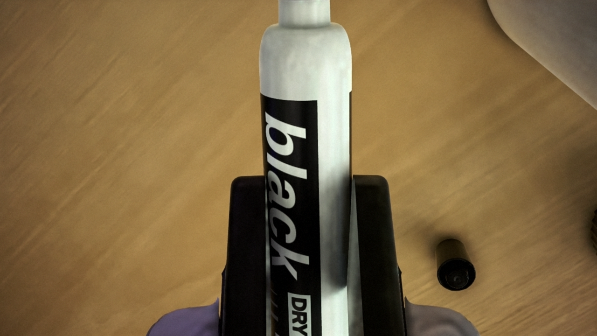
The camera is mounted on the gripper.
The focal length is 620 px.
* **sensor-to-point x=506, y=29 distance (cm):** 25
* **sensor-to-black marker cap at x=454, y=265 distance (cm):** 30
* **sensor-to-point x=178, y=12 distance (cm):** 29
